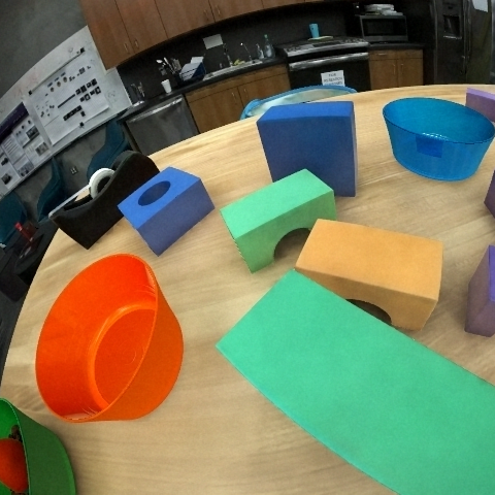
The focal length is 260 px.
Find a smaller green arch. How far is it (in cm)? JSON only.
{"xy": [305, 191], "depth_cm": 17.7}
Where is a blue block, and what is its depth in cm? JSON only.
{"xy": [163, 203], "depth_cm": 21.3}
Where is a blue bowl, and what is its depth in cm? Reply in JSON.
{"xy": [442, 153], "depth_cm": 18.2}
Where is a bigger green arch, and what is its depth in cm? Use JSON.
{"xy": [405, 417], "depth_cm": 4.9}
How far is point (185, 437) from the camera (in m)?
0.118
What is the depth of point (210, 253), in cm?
21.3
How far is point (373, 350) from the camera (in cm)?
6.3
